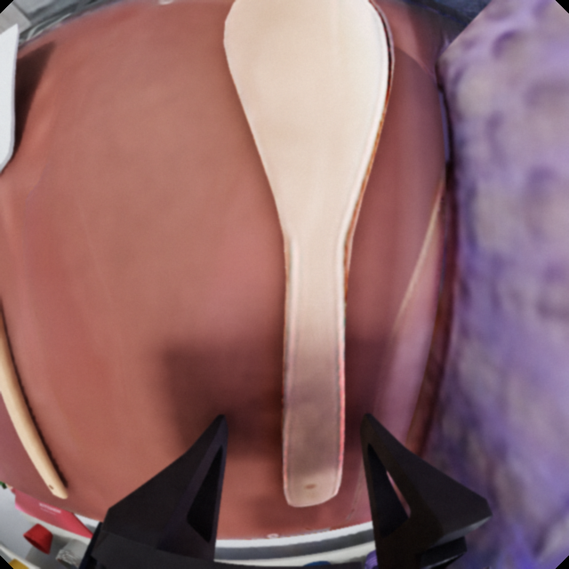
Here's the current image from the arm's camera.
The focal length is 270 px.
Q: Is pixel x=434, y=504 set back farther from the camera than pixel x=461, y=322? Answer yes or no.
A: no
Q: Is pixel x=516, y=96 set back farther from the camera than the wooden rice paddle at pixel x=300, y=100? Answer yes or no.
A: no
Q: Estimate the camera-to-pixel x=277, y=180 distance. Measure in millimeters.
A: 100mm or so.
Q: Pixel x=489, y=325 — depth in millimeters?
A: About 82mm.
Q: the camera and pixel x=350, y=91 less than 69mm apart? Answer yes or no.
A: no
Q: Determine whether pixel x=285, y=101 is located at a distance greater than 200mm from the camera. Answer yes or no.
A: no
